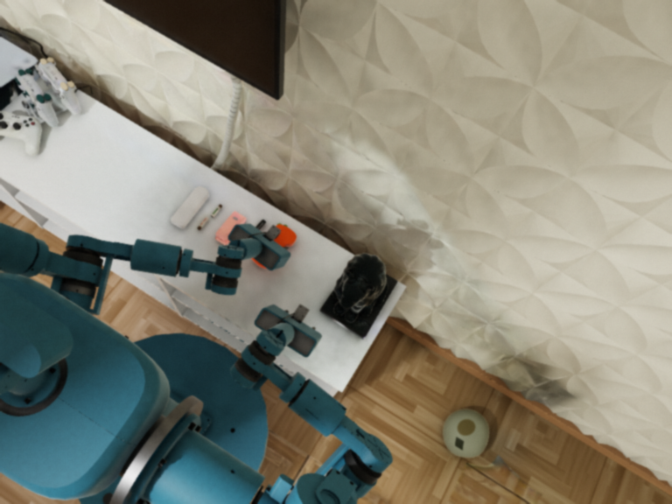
**Question:** Which is closer: the spiral cable cover @ (238, 81), the point at (56, 215)? Tell me briefly.
**Answer:** That would be the spiral cable cover @ (238, 81).

**Question:** Which is closer: the pale green rounded ornament @ (458, 426), the point at (171, 416)? Tell me briefly.
**Answer:** That would be the point at (171, 416).

**Question:** Which is closer: the black statue @ (360, 276), the point at (63, 88)? Tell me briefly.
**Answer:** That would be the black statue @ (360, 276).

**Question:** Which is closer: the point at (71, 345), the white game controller @ (46, 115)? Tell me briefly.
**Answer:** That would be the point at (71, 345).

**Question:** Which is closer: the point at (384, 360), the point at (236, 3)? Tell me briefly.
**Answer:** That would be the point at (236, 3).

